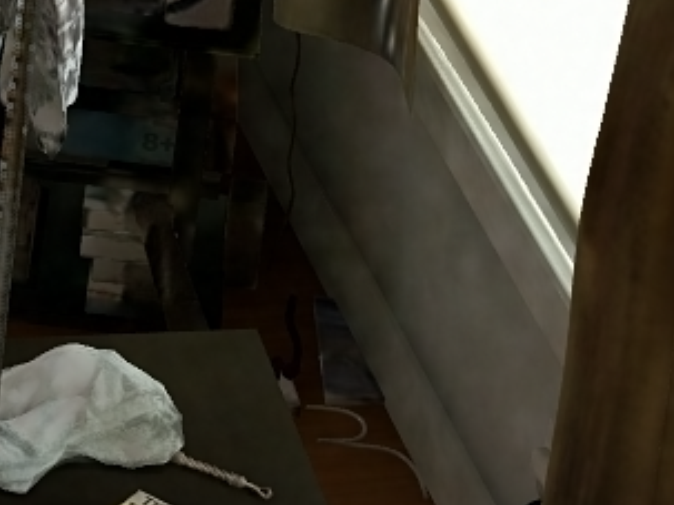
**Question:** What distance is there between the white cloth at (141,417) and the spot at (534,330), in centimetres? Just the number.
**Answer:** 64

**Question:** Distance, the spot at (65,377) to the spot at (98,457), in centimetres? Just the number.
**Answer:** 13

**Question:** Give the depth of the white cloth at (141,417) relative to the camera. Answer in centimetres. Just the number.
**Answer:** 536

